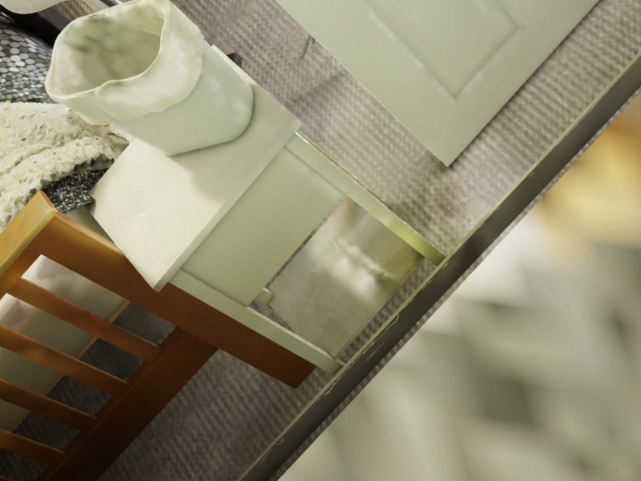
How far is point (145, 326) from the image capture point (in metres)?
3.19

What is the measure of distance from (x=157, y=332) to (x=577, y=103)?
1.18 m

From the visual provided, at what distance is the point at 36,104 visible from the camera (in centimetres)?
273.2

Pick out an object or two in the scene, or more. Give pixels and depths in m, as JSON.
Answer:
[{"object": "bin", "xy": [129, 67], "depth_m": 2.334}, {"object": "bedside cabinet", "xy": [255, 182], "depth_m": 2.297}]

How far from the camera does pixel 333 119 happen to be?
3129 mm

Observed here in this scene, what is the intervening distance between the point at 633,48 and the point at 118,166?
45.23 inches

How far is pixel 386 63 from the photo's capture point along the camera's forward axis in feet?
8.47

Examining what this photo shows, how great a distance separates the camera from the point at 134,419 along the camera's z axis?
2644 millimetres

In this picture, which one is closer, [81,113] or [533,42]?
[81,113]

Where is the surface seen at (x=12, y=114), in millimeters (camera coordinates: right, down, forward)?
(-651, -266, 2674)

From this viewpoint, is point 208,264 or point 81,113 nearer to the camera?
point 81,113

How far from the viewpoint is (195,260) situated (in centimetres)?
232.2

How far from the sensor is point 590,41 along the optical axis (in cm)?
281.2

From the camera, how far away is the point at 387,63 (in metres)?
2.58

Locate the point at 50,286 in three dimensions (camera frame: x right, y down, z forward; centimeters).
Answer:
(-51.0, 8.7, 238.6)

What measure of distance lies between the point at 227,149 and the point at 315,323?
610mm

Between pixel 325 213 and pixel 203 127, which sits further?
pixel 325 213

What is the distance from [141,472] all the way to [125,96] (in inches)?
47.32
